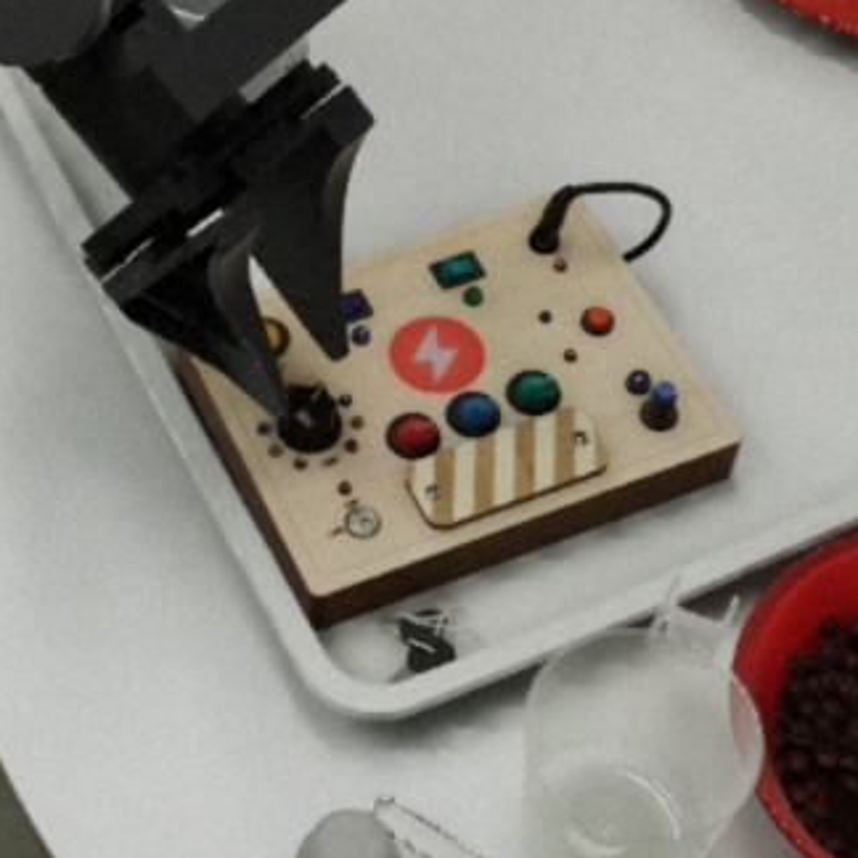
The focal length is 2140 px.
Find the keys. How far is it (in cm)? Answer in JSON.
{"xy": [419, 623], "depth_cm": 85.8}
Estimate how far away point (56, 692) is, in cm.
86.4
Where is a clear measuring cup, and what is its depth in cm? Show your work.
Position in the image: (642, 708)
Endpoints: (524, 741), (762, 741)
Span in the image = 762 − 524 = 238 px
True span ≈ 8.6 cm
Distance = focal length × true span ÷ span in the image = 2140 × 8.6 ÷ 238 = 77.3 cm
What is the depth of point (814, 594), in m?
0.819
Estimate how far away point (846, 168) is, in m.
0.996
